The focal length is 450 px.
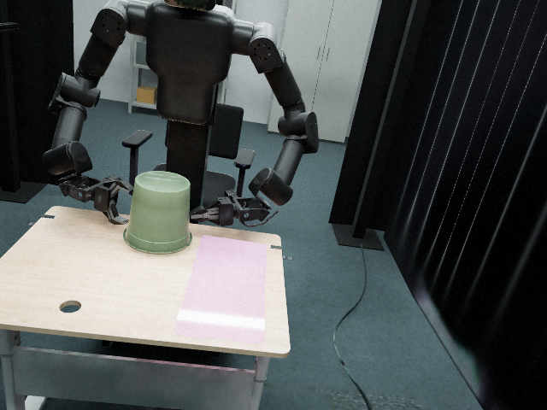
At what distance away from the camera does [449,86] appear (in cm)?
251.9

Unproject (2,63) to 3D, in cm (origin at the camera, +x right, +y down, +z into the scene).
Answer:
(-154.1, -80.3, 254.1)

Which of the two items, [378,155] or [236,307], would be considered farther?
[378,155]

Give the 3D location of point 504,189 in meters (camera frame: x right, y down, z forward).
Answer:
(0.976, -0.067, 1.888)

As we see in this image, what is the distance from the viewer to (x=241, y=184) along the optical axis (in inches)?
89.67

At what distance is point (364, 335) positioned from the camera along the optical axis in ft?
7.121

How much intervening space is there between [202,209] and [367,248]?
181.4 cm

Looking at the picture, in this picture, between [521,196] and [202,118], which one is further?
[521,196]

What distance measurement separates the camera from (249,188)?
146.0cm

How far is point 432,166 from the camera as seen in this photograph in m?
2.515

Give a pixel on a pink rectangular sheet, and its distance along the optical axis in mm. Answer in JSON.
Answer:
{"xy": [220, 271], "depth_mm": 1346}

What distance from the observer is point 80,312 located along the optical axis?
1.091m

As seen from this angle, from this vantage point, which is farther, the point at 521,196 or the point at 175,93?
the point at 521,196

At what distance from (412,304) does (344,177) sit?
38.84 inches

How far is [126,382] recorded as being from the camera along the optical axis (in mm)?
1325

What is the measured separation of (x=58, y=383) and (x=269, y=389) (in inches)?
31.28

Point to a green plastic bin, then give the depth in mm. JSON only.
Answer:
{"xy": [160, 233], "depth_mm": 1351}

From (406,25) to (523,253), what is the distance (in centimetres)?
150.4

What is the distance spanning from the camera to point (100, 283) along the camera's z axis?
3.951 feet
